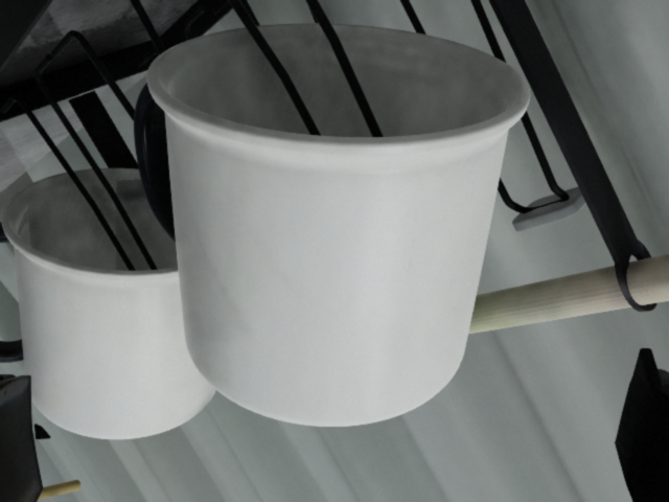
For this frame, decide whether the end effector is aligned with the black wire rack at (x=518, y=307) to within 3.4 centimeters. True or false?

false

What translation, sideways and vertical only, points the jaws at the point at (x=574, y=139)? Give it in centimetres.

7.0 centimeters to the right and 2.9 centimeters up, then it's aligned.

what sideways move puts the gripper in line with the point at (x=532, y=131)? Give it in centimetres.

Maybe 7.0 centimeters to the right.

